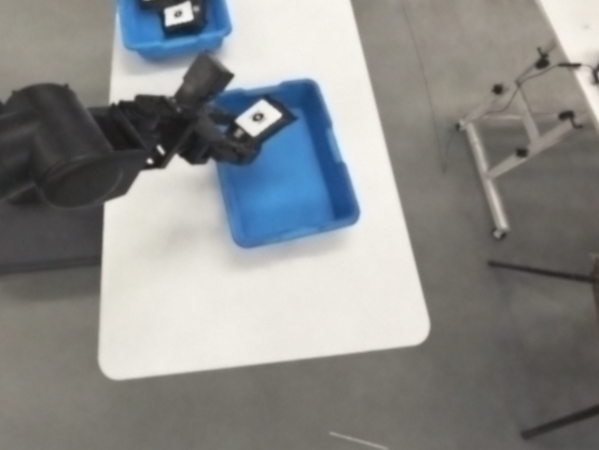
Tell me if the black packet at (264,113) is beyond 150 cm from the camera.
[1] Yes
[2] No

[2] No

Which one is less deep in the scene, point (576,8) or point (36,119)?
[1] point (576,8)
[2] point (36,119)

[2] point (36,119)

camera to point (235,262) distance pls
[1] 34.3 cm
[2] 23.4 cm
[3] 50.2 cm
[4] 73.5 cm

[4] 73.5 cm

